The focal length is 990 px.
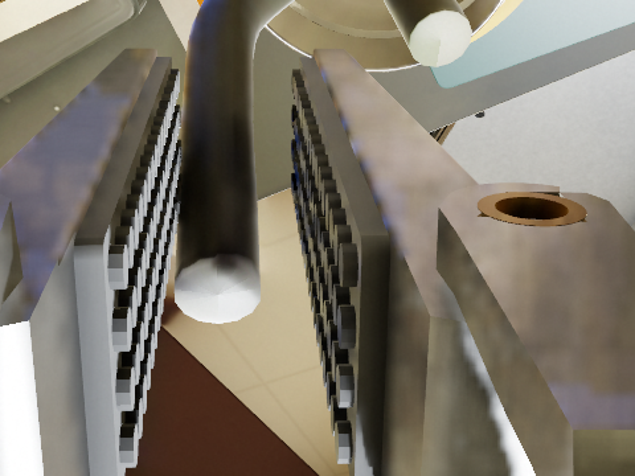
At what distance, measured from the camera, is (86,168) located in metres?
0.078

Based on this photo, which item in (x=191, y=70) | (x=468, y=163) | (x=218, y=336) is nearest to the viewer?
(x=191, y=70)

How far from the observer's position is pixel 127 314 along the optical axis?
0.069m

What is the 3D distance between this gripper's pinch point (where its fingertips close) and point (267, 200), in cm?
130.5

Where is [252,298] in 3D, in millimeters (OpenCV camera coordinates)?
(-8, 8, 124)

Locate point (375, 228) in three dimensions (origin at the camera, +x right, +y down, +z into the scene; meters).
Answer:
(0.004, -0.001, 0.068)

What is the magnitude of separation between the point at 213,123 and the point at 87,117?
0.046 meters

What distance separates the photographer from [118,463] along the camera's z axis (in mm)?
71

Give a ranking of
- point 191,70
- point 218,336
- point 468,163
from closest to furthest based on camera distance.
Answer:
1. point 191,70
2. point 468,163
3. point 218,336

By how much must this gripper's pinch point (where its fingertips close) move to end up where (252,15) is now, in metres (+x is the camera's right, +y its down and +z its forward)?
(0.000, -0.023, 0.029)

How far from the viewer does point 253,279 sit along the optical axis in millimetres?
122

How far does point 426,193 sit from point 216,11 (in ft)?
0.318

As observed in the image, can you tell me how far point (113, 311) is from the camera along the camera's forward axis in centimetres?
6.9

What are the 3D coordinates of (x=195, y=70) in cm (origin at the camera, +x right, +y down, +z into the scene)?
(-1.9, -2.6, 15.1)

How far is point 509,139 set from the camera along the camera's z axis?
95.7 cm

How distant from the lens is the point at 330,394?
80 mm

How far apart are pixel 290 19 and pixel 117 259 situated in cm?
16.1

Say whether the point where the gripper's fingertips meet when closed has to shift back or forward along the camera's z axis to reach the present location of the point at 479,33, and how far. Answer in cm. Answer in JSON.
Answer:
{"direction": "forward", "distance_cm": 9.5}

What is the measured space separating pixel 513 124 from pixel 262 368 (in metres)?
0.821

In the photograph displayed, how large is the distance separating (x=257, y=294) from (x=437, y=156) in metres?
0.047

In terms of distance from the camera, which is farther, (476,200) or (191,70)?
(191,70)

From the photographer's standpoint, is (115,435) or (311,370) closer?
(115,435)

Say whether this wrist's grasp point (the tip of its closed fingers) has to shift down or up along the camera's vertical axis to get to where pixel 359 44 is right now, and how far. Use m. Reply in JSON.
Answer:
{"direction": "up", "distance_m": 0.029}

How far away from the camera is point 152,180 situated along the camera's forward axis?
9.0 cm

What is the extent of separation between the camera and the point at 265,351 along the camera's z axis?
5.323 ft

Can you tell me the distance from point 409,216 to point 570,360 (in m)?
0.031

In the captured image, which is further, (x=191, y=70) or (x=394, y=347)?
(x=191, y=70)
